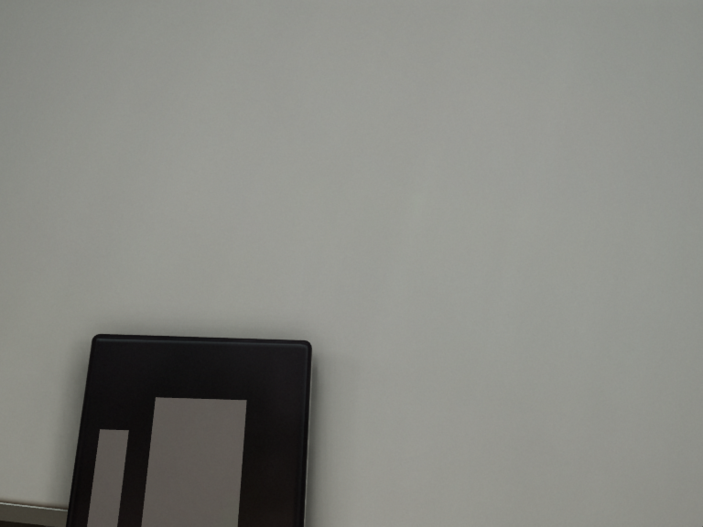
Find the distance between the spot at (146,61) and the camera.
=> Maybe 0.215 metres.
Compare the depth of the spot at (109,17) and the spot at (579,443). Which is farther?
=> The spot at (109,17), by depth.
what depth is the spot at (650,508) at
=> 0.178 metres or so.
